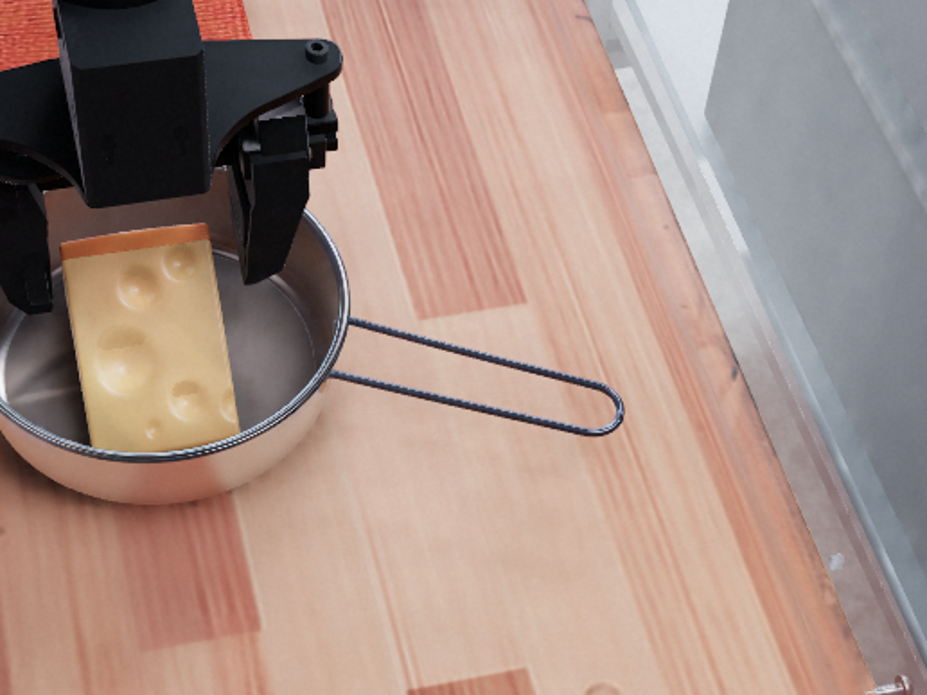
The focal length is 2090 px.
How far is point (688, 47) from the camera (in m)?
1.160
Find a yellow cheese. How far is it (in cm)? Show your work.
Position in the image: (176, 399)
Edges: (75, 353), (224, 329)
Span in pixels = sqrt((224 - 75)^2 + (353 - 329)^2) = 151 px
Physical span: about 3.8 cm
Depth = focal length * physical span / span in pixels = 2090 * 3.8 / 151 = 52.6 cm
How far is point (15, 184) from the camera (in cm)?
48.6
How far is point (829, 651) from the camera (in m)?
0.511
